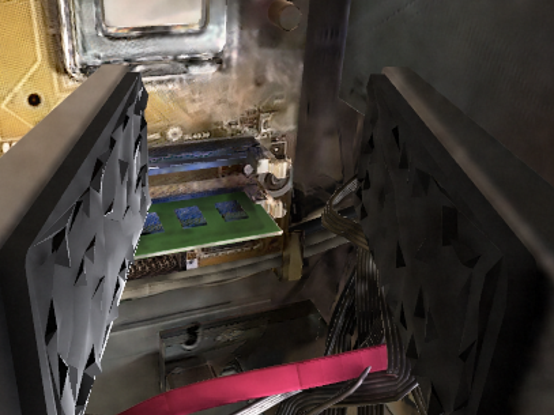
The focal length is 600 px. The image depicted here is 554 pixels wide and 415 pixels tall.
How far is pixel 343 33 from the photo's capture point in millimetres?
214

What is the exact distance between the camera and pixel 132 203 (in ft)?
0.254

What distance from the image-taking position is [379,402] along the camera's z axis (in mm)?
172

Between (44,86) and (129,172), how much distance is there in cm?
11.2

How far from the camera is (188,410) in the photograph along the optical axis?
0.559ft

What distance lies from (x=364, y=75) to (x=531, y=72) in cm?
6.9

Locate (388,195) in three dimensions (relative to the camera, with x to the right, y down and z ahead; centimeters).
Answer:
(1.4, -0.2, 7.5)

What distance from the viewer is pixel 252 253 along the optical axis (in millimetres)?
234

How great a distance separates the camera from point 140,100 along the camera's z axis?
8.3 centimetres

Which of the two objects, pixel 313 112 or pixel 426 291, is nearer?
pixel 426 291

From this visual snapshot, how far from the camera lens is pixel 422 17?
168mm

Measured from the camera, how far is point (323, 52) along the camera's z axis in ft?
0.702

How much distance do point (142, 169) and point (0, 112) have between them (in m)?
0.107

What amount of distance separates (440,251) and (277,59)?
0.500ft

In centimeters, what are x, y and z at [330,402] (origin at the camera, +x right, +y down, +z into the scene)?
(1.5, 5.7, 17.8)

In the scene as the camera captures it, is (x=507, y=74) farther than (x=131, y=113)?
Yes

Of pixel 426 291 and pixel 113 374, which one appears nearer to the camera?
pixel 426 291

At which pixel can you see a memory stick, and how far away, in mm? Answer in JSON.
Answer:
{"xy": [234, 208], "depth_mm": 197}
